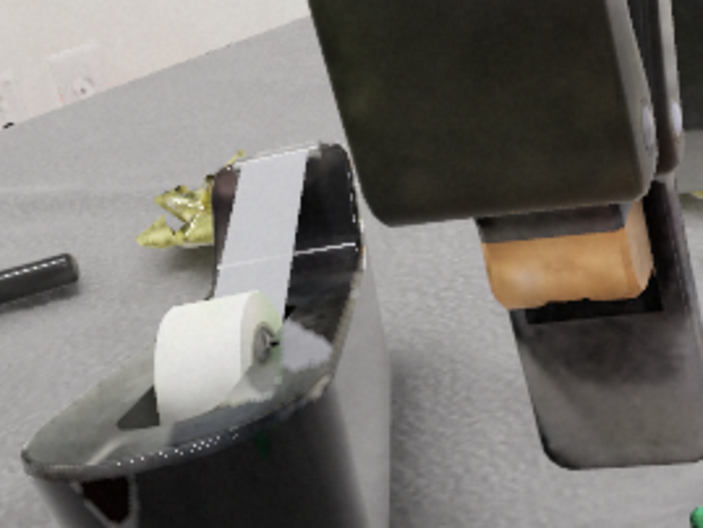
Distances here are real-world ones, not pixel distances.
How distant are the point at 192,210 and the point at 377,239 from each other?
0.224 ft

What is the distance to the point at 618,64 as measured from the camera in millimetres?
117

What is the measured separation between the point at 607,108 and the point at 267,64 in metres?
0.64

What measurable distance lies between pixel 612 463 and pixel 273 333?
161 mm

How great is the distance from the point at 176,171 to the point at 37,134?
6.00 inches

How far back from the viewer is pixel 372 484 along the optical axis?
1.019 feet

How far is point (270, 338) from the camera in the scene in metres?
0.32

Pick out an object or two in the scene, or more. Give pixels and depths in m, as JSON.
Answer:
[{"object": "gold bow", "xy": [199, 199], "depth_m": 0.498}, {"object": "black tape dispenser", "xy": [265, 484], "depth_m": 0.261}]

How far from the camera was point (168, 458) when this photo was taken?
25.1cm

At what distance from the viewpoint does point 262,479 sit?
0.26 meters

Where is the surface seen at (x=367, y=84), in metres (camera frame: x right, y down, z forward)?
(0.001, -0.016, 0.124)

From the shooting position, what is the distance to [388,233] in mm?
487

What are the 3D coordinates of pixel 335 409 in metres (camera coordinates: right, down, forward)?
(-0.003, 0.029, 0.277)

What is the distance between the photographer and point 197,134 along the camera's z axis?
66.2 cm

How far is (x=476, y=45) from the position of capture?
0.12 m
